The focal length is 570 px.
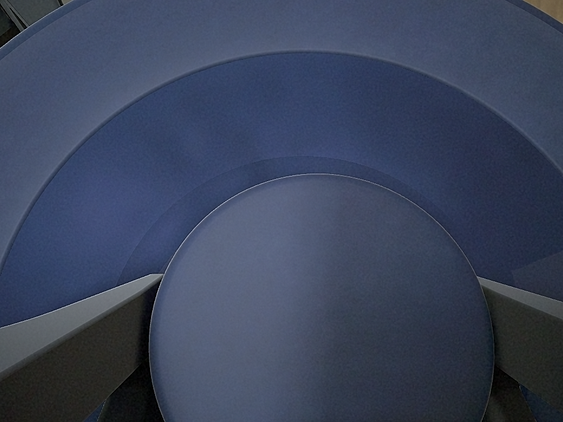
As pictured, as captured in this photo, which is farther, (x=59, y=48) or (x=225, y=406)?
(x=59, y=48)

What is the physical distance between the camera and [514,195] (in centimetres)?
10.0

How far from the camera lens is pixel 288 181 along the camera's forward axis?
7.9 centimetres

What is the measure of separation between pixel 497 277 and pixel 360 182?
42 millimetres

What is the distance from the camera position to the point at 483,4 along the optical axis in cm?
10.8

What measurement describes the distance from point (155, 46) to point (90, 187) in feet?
0.087

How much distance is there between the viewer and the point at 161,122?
3.93 inches

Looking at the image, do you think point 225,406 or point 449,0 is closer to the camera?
point 225,406

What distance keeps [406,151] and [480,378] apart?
48 millimetres

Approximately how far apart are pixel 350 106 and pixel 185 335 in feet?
0.177

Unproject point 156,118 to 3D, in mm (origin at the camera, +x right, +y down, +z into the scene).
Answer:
(-22, -16, 99)

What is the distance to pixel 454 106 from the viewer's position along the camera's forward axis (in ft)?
0.326

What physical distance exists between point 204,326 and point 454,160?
5.7cm

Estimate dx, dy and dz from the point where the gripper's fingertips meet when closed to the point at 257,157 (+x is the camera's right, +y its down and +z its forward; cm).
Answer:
(-0.9, -2.7, 1.5)

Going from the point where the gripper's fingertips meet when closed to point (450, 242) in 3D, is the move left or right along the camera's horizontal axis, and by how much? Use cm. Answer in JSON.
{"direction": "right", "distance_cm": 1.8}

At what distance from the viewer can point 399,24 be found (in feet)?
0.334

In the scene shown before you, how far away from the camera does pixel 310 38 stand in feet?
0.326

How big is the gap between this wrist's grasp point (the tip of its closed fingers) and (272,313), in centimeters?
2.4

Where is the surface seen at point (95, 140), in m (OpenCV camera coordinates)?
(-0.031, -0.012, 0.095)

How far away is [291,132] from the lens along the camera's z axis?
10.9 centimetres

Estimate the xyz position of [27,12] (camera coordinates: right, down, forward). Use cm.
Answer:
(-8.4, -6.6, 19.1)

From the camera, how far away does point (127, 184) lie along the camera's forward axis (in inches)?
3.99

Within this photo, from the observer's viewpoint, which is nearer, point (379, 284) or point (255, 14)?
point (379, 284)

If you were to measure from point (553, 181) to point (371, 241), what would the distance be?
1.54 inches
